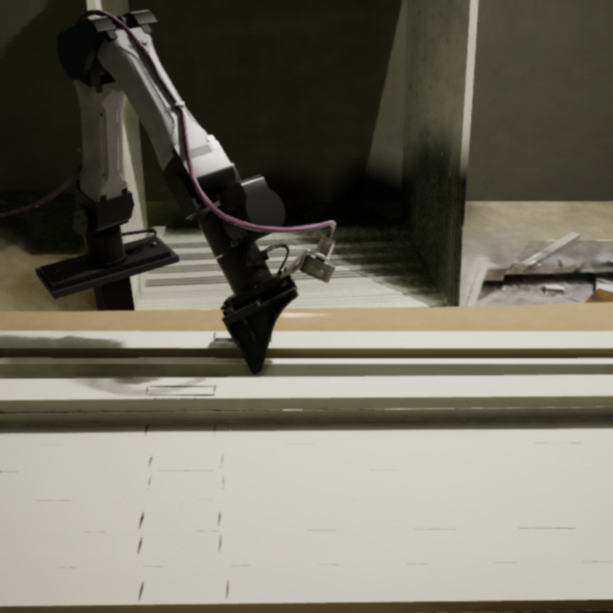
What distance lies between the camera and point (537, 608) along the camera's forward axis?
0.665 metres

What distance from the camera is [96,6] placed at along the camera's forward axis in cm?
211.5

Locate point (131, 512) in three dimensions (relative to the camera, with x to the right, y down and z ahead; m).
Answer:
(-0.185, 0.218, 0.740)

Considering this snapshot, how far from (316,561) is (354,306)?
1947 mm

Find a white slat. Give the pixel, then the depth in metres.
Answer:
(482, 430), 0.851 metres

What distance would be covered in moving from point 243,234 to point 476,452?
14.94 inches

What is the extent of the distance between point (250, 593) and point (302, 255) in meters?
0.413

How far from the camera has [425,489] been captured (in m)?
0.771

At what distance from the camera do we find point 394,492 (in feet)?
2.517

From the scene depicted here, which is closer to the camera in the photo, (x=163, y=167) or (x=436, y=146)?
(x=163, y=167)

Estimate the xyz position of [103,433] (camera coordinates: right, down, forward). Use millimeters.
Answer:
(-243, 152, 841)

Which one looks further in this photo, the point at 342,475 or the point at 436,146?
the point at 436,146

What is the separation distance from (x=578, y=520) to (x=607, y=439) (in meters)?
0.144

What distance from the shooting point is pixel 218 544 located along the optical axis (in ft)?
2.322

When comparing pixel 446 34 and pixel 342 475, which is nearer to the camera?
pixel 342 475

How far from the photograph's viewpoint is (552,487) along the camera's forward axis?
0.776 m

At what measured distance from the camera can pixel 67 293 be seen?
3.798 ft

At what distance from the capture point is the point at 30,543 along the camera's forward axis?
70.7cm
